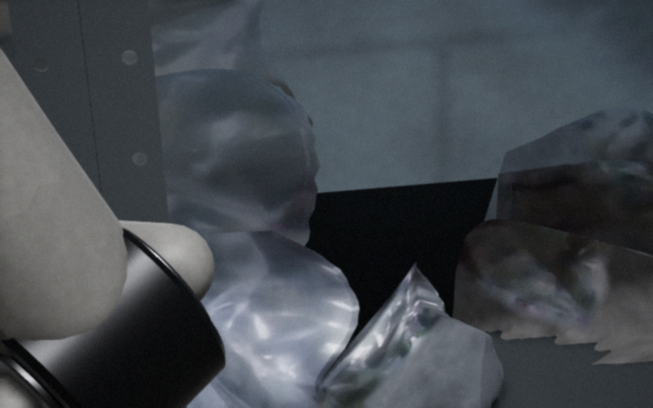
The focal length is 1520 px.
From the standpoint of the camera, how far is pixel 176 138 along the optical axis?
39.05 inches

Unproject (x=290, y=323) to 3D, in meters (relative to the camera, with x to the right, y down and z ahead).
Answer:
(-0.024, 0.079, 1.002)

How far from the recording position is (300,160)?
1010 millimetres

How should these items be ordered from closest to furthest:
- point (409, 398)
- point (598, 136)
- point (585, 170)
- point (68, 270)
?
1. point (68, 270)
2. point (409, 398)
3. point (585, 170)
4. point (598, 136)

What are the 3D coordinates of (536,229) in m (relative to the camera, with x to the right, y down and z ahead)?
(0.146, 0.018, 1.055)

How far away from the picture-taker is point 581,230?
1130 millimetres

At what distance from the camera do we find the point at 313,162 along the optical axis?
101.6 centimetres

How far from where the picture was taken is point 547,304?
1068 mm

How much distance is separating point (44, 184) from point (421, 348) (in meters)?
0.490

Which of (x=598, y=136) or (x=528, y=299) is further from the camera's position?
(x=598, y=136)

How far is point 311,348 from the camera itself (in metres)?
1.002

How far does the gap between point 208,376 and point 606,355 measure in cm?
51.8

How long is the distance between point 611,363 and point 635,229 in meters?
0.129

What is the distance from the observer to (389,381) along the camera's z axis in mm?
980

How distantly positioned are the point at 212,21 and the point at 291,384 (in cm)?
26.3

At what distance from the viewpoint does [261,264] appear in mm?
992

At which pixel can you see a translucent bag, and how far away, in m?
[572, 289], 1.061 m

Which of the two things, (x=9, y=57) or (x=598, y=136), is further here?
(x=598, y=136)
